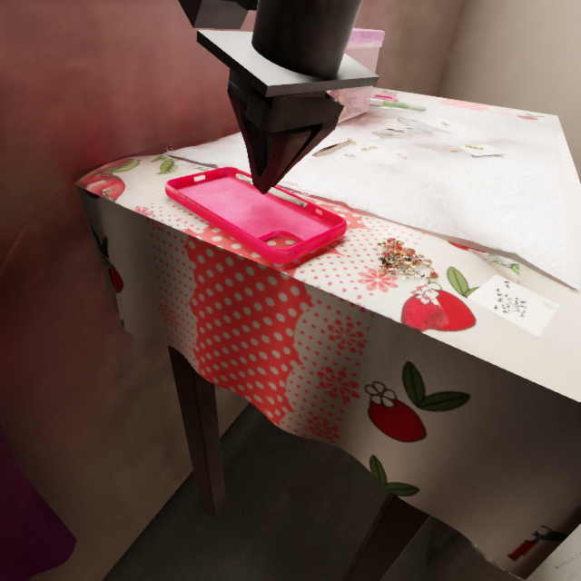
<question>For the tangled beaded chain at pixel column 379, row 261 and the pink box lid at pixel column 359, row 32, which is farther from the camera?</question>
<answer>the pink box lid</answer>
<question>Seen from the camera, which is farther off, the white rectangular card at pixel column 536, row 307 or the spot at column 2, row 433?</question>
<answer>the spot at column 2, row 433</answer>
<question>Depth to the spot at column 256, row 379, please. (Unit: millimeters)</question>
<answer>307 mm</answer>
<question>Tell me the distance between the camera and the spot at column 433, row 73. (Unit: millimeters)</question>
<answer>1414 mm</answer>
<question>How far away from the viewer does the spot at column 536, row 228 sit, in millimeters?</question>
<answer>306 mm</answer>
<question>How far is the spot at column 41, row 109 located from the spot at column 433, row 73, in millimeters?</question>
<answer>1529 mm</answer>
